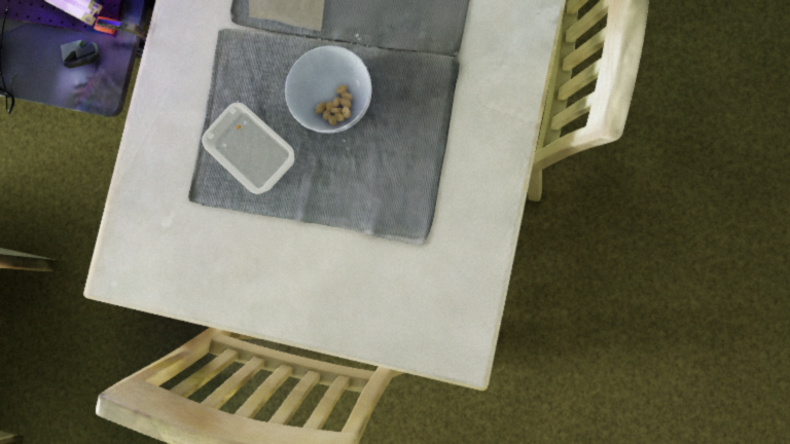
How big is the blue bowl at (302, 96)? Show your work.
True size ≈ 14.7 cm
Opposite edges: (328, 46), (328, 132)
Apparent size = 132 − 46 = 86 px
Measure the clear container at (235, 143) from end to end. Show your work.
True size ≈ 15.7 cm
Opposite edges: (216, 119), (280, 177)
Apparent size = √((280 − 216)² + (177 − 119)²) = 86 px
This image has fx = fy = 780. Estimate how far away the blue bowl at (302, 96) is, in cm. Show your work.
Distance from the camera = focal length × true size / apparent size = 780 × 14.7 / 86 = 133.3 cm
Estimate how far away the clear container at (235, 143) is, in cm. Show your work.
Distance from the camera = focal length × true size / apparent size = 780 × 15.7 / 86 = 142.4 cm
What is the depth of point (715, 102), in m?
2.036
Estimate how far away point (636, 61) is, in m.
1.209
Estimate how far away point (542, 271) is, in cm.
205.6
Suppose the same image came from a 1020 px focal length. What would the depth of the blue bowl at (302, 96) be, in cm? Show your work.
Distance from the camera = focal length × true size / apparent size = 1020 × 14.7 / 86 = 174.3 cm
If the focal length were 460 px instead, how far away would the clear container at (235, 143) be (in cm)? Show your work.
Distance from the camera = focal length × true size / apparent size = 460 × 15.7 / 86 = 84.0 cm
